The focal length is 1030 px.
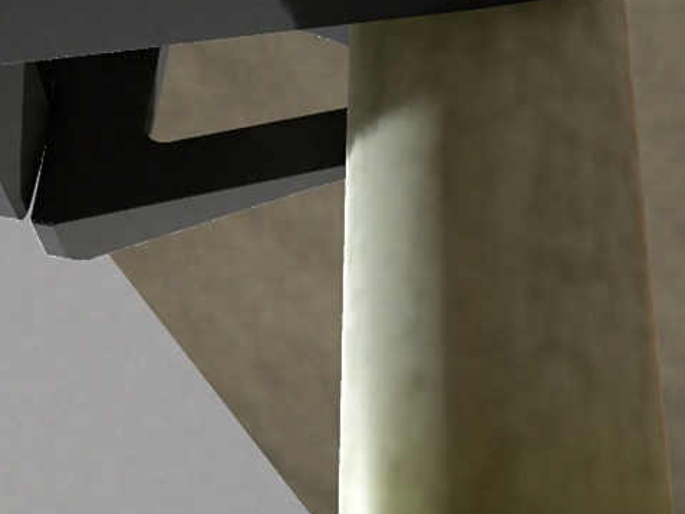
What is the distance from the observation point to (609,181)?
12.2 centimetres

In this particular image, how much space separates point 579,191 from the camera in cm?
11.9

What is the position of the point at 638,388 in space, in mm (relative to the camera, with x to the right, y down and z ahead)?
(33, 15, 115)

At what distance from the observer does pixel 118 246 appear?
17.1cm

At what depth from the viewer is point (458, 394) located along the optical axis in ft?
0.36

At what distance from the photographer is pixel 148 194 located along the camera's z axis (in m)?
0.16

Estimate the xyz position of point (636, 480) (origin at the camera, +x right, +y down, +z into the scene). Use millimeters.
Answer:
(32, 24, 110)

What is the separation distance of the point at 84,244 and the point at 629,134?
8.7cm

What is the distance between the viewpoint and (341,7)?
11.8 centimetres

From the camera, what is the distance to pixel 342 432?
12.4cm

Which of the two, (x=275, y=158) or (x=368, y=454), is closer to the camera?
(x=368, y=454)

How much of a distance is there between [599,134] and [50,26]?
64 mm

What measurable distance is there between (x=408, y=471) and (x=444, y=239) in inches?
1.04

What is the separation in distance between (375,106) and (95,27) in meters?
0.04

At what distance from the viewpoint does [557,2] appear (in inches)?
5.06

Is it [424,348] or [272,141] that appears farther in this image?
[272,141]

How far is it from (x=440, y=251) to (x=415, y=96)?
21 millimetres

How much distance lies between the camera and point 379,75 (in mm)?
132

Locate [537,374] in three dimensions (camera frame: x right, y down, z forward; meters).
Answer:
(0.021, 0.013, 0.110)

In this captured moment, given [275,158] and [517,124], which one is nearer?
[517,124]
